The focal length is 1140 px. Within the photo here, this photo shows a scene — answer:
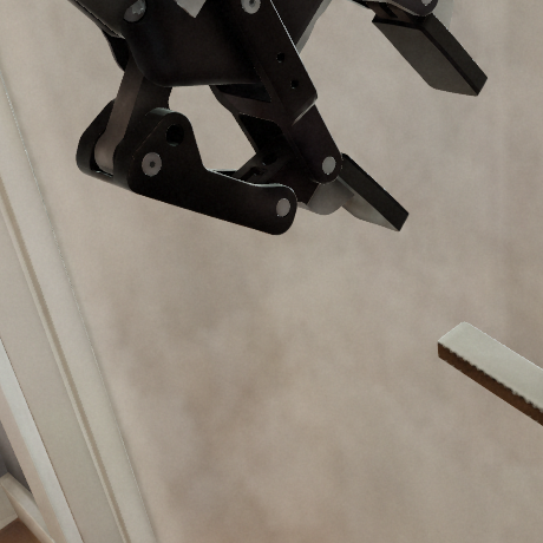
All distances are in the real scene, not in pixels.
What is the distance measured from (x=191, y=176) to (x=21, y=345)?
3.404ft

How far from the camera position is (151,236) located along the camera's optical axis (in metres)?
1.02

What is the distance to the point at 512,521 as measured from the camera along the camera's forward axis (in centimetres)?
77.0

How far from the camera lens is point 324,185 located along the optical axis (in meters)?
0.34

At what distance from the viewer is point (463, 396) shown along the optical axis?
0.73 meters

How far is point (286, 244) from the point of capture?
2.693 ft

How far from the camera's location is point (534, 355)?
648 millimetres

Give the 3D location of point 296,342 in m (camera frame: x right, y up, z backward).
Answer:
(0.020, -0.056, -0.895)

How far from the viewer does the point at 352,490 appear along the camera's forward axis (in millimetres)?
963

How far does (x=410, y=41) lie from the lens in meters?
0.36

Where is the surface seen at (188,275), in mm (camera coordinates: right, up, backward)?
(-72, -4, -1001)

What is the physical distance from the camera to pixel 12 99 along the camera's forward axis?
3.678 feet

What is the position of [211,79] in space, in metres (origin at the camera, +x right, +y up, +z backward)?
(-0.016, 0.050, -0.300)
